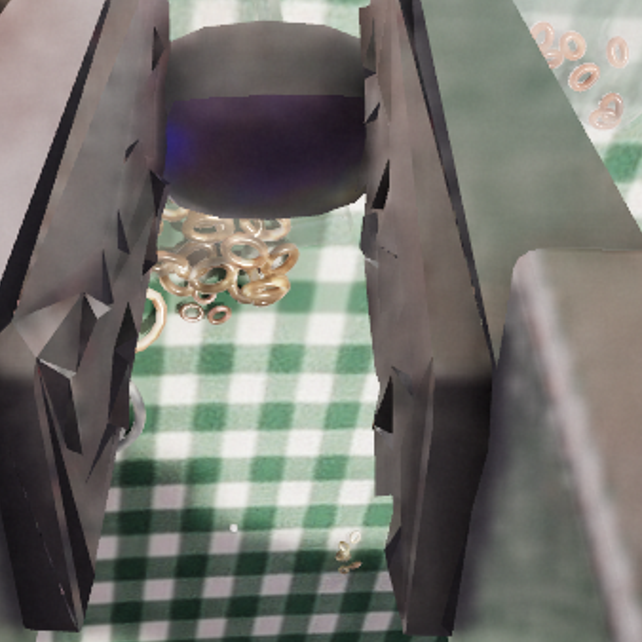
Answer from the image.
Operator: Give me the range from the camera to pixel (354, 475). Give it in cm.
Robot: 25.4 cm, roughly.
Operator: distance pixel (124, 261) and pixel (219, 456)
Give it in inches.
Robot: Straight line: 7.7 in.
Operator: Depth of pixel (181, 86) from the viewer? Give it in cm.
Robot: It's roughly 6.6 cm from the lens.
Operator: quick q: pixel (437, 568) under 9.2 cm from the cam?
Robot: Yes
